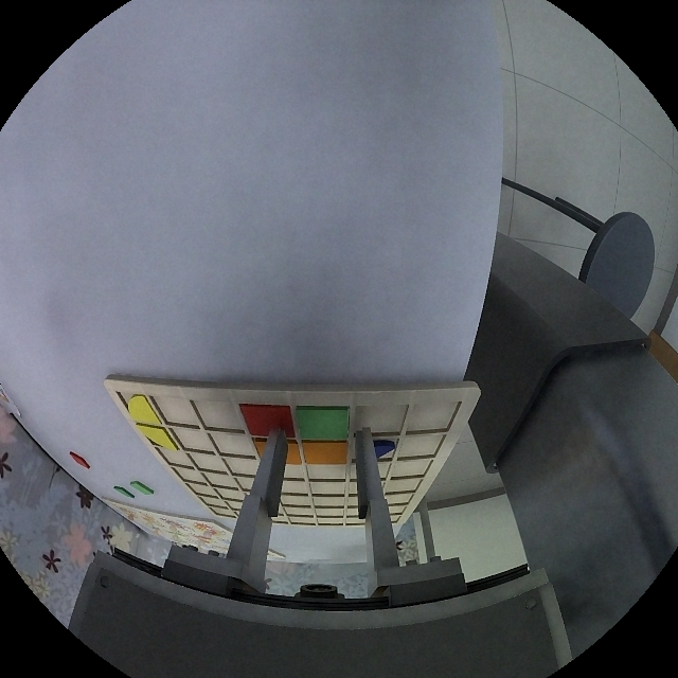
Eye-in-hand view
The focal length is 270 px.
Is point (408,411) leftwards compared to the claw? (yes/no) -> No.
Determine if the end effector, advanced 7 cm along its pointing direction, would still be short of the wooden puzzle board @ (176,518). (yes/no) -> No.
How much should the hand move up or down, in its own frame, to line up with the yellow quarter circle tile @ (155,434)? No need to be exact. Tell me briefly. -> You'd move 2 cm down.
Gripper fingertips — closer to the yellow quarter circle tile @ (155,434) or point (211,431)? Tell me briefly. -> The closer one is point (211,431).
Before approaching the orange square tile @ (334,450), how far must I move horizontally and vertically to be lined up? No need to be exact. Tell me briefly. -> Just 1 cm to the right and 2 cm down.
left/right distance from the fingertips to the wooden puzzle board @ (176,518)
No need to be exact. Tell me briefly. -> Something like 23 cm to the left.
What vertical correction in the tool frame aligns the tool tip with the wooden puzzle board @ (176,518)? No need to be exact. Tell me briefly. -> Looks like 26 cm down.
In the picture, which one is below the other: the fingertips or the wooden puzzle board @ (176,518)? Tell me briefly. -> In the picture, the wooden puzzle board @ (176,518) is below the fingertips.
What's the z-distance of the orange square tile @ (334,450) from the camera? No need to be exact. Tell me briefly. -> Estimated at 15 cm.
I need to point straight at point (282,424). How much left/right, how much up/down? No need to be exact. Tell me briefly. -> I'd say 2 cm to the left and 0 cm up.
